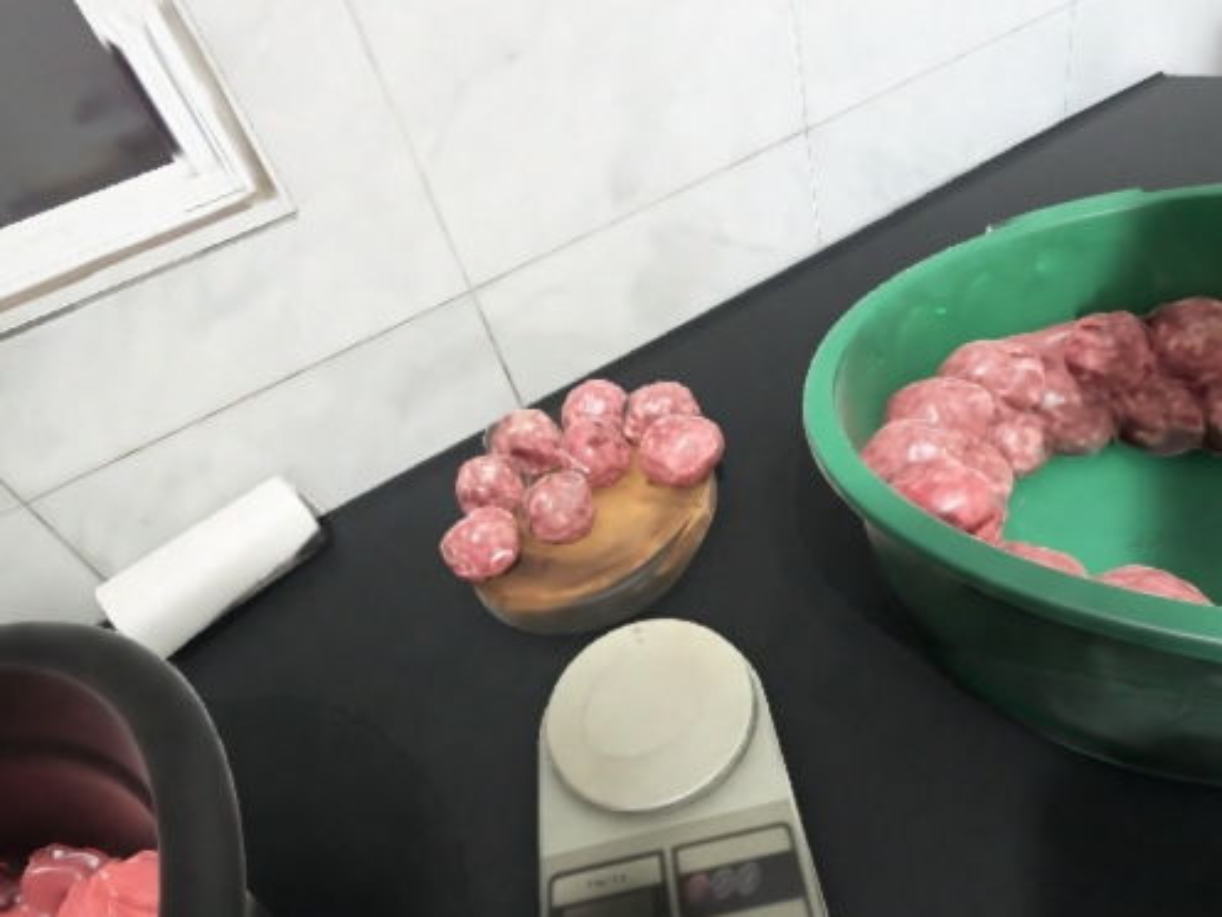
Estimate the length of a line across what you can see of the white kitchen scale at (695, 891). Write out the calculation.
True span ≈ 15.2 cm
Edges: (539, 832), (788, 777)
Span in pixels = √((788 − 539)² + (832 − 777)²) = 255 px
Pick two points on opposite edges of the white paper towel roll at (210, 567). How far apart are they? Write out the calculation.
True span ≈ 8.6 cm
Edges: (187, 532), (236, 606)
Span in pixels = √((236 − 187)² + (606 − 532)²) = 89 px
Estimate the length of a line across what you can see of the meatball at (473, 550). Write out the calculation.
True span ≈ 6.4 cm
Edges: (451, 568), (514, 520)
Span in pixels = √((514 − 451)² + (568 − 520)²) = 79 px
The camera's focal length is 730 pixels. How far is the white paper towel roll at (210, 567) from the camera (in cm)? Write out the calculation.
Distance from the camera = focal length × true span ÷ span in pixels = 730 × 8.6 ÷ 89 = 70.5 cm
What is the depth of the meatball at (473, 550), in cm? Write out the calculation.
Distance from the camera = focal length × true span ÷ span in pixels = 730 × 6.4 ÷ 79 = 59.1 cm
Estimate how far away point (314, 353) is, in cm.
74.4
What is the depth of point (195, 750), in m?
0.256
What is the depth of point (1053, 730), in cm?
40.8
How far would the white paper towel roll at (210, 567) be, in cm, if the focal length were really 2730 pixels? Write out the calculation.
Distance from the camera = focal length × true span ÷ span in pixels = 2730 × 8.6 ÷ 89 = 263.8 cm
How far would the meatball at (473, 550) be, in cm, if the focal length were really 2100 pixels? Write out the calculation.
Distance from the camera = focal length × true span ÷ span in pixels = 2100 × 6.4 ÷ 79 = 170.1 cm
